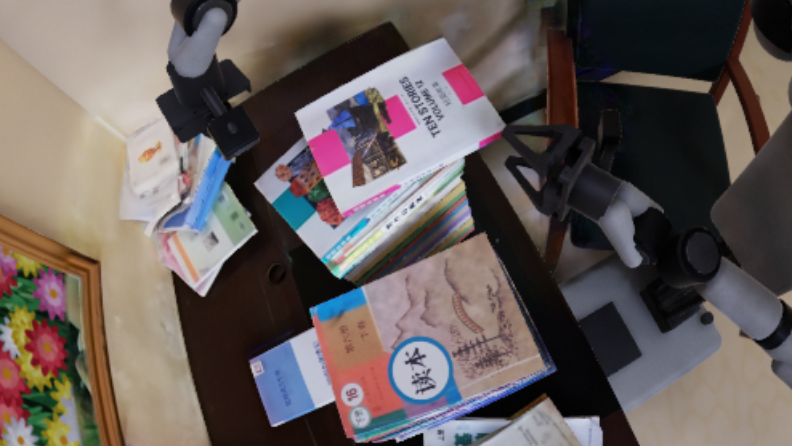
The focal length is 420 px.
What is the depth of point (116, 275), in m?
0.750
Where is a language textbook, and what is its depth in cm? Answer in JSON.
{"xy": [436, 320], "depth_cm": 50.8}
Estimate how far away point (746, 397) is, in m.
1.139
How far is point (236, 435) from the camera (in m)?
0.751
